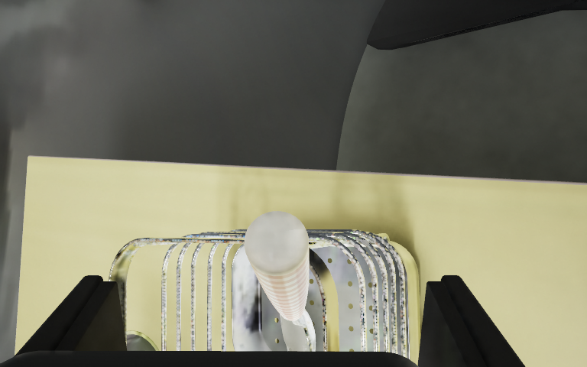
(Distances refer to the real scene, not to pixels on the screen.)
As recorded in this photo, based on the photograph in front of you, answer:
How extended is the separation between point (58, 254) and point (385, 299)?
0.29 m

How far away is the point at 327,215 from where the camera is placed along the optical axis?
10.57 inches

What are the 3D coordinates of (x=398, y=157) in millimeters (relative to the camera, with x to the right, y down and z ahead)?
(215, -54, 1019)

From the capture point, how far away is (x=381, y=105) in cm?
104.4

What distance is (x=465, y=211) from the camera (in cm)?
23.1

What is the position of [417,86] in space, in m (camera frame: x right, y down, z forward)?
(0.251, -0.195, 1.004)

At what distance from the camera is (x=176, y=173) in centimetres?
32.8

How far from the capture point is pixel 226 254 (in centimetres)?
26.2

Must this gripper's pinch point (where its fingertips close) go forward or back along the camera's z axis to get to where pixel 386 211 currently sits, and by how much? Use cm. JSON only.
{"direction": "forward", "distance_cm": 14.4}

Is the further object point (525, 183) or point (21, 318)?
point (21, 318)

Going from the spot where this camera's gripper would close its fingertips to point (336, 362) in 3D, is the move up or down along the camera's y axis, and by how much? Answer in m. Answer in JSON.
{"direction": "up", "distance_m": 0.022}

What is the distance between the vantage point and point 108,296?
0.322 feet

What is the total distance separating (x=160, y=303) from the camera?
1.086ft

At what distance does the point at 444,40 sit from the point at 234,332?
863 millimetres

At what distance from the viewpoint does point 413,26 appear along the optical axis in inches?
39.44

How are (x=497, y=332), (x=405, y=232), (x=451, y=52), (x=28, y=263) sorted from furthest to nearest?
1. (x=451, y=52)
2. (x=28, y=263)
3. (x=405, y=232)
4. (x=497, y=332)

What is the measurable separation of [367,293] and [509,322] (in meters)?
0.07

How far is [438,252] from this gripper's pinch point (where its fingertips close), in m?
0.15

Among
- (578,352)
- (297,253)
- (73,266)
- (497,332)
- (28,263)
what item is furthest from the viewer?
(28,263)

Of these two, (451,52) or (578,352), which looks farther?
(451,52)

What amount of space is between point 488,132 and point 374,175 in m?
0.75

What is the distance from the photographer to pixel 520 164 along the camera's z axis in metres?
0.90

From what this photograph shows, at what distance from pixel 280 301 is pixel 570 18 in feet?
3.05

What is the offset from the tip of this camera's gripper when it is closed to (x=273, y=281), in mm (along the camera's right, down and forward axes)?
(0, -7, 12)

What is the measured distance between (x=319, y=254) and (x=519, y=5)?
0.83 meters

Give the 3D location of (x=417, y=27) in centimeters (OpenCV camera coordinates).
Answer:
(24.9, -31.1, 99.6)

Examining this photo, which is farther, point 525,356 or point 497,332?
point 525,356
